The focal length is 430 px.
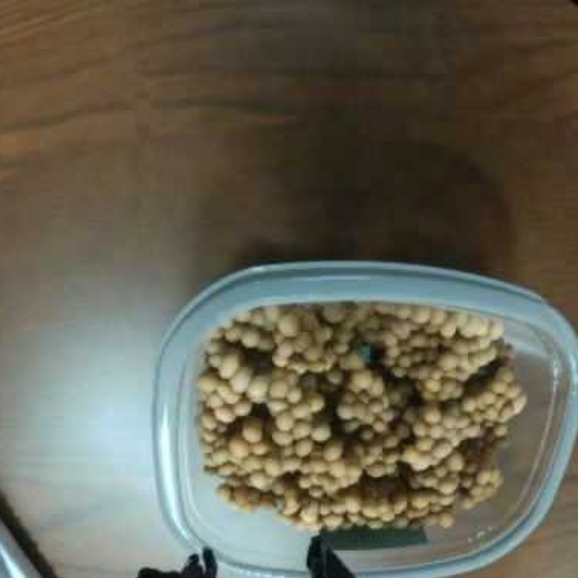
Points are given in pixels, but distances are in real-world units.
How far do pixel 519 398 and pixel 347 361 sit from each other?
0.249ft

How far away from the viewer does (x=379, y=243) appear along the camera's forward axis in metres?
0.203

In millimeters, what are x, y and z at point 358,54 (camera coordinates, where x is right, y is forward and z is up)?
(36, 191, 115)

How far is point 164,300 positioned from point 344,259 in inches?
3.40

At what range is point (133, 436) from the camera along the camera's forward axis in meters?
0.203

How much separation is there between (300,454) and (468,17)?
0.235m

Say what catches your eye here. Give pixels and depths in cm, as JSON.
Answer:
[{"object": "clear plastic container", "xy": [204, 516], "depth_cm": 14.4}]

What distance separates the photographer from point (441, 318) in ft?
0.520

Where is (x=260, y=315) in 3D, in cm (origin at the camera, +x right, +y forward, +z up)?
(-1.1, 16.1, -1.0)

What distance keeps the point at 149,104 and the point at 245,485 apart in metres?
0.178

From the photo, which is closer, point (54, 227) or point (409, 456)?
point (409, 456)

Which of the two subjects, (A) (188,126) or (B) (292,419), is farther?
(A) (188,126)

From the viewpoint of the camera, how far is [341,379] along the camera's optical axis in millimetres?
174

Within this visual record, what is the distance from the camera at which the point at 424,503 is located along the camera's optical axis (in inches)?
6.38

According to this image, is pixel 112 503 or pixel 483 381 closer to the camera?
pixel 483 381

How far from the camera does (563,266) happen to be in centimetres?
21.3

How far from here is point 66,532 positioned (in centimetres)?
20.7

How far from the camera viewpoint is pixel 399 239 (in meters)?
0.203
